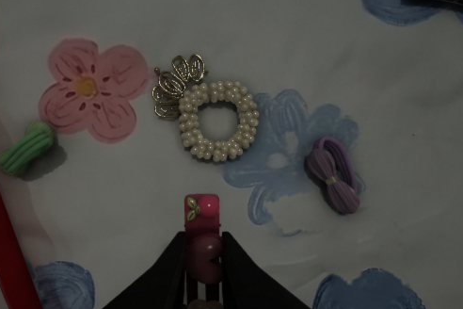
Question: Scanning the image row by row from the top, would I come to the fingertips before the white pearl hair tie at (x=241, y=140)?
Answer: No.

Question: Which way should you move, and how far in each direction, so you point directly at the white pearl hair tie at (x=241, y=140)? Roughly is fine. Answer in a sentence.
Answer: Adjust 1 in to the right and 1 in up.

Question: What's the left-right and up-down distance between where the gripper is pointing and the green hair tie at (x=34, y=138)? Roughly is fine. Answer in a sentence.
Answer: Adjust 4 in to the left and 1 in up.

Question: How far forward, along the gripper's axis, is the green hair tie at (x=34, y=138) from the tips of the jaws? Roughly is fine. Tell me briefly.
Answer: Roughly 3 in ahead of the tips.

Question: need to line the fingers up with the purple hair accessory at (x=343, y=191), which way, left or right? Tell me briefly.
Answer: Right, judging by the image.

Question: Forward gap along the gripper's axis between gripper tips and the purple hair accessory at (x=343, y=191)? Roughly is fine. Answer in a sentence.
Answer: It's 3 in.

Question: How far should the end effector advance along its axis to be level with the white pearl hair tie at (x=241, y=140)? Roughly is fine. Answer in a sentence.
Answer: I'd say 4 in.

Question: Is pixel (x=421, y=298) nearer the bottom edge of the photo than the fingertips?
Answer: Yes.

